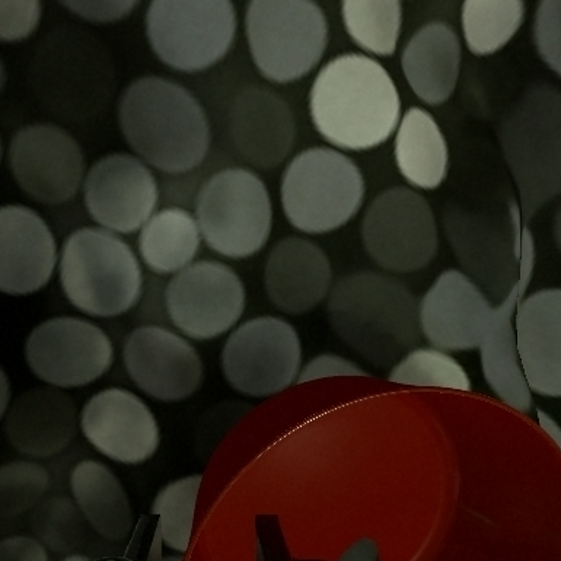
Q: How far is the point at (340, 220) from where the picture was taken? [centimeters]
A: Approximately 19.2cm
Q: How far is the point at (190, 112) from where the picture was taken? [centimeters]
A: Approximately 16.8cm
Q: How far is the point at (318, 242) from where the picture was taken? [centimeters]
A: Approximately 19.2cm
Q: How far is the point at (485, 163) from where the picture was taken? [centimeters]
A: Approximately 21.0cm
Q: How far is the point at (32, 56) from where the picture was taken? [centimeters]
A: Approximately 15.7cm
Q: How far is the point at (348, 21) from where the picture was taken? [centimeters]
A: Approximately 18.2cm
